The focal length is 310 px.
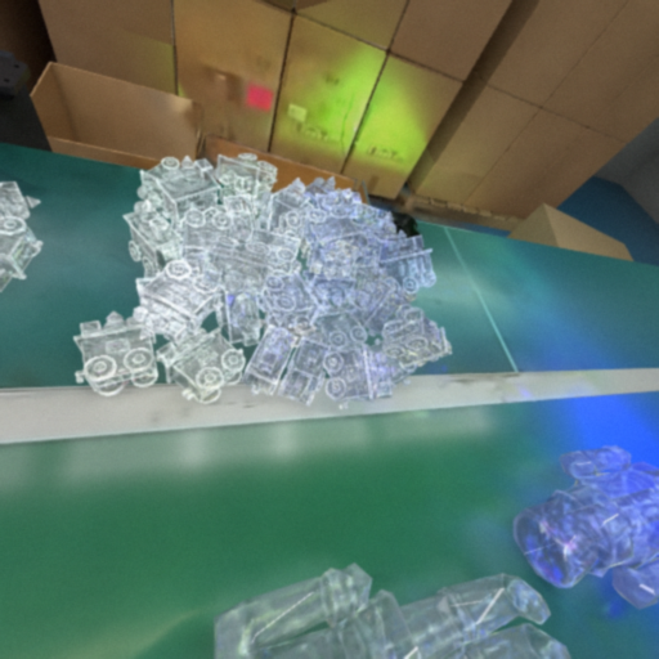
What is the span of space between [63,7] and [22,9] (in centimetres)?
51.0

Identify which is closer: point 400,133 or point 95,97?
point 95,97

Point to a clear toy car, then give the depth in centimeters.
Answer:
[269, 366], 25.8 centimeters

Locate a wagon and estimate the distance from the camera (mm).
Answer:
(158, 246), 299 mm

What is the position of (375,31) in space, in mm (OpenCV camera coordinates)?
(167, -1092, 1140)

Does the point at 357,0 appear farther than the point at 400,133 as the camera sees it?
No

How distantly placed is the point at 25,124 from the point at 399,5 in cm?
124.8

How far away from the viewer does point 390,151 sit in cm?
154.9

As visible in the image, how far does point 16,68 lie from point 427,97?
143.7 centimetres

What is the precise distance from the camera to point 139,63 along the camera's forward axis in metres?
1.113

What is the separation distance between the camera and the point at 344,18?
1.096 meters

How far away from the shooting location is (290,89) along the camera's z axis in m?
1.254

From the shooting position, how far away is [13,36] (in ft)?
3.828

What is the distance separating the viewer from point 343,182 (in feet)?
3.992

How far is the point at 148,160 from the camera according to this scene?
870 millimetres

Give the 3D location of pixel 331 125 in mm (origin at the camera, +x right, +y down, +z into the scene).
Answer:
(9, -918, 1399)

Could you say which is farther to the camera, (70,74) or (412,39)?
(412,39)

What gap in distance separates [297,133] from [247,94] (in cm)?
25.0

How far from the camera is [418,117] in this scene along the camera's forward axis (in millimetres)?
1431
